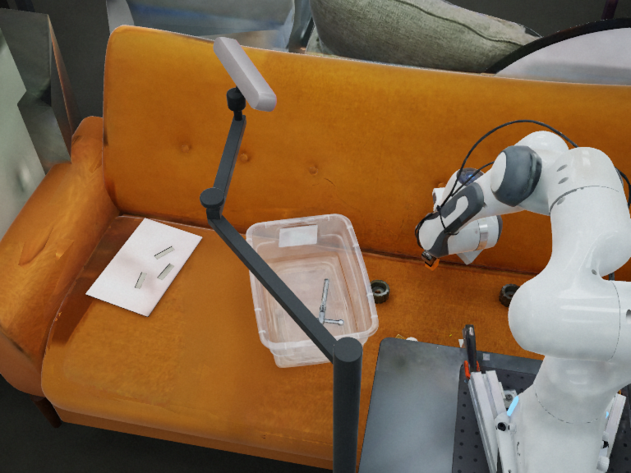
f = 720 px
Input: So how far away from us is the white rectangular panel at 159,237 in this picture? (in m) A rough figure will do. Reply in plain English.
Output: The white rectangular panel at 159,237 sits 2.0 m from the camera.
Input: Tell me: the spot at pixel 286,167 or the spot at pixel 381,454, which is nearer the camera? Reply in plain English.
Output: Weighing the spot at pixel 286,167 against the spot at pixel 381,454 for camera distance, the nearer is the spot at pixel 381,454.
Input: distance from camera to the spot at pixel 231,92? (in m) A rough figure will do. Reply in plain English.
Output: The distance from the camera to the spot at pixel 231,92 comes out to 1.1 m.
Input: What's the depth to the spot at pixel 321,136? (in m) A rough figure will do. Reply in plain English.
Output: From the viewpoint of this photo, the spot at pixel 321,136 is 1.9 m away.
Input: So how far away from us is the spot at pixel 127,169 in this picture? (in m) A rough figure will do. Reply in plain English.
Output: In camera coordinates, the spot at pixel 127,169 has a depth of 2.0 m.
